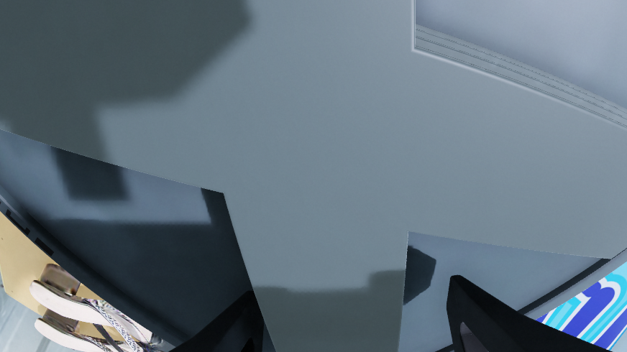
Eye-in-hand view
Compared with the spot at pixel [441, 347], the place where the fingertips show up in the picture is higher.
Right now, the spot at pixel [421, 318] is 0.037 m from the gripper tips.
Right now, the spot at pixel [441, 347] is 0.063 m from the gripper tips.
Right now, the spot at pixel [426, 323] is 0.042 m from the gripper tips.
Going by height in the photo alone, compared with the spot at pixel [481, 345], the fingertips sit higher.
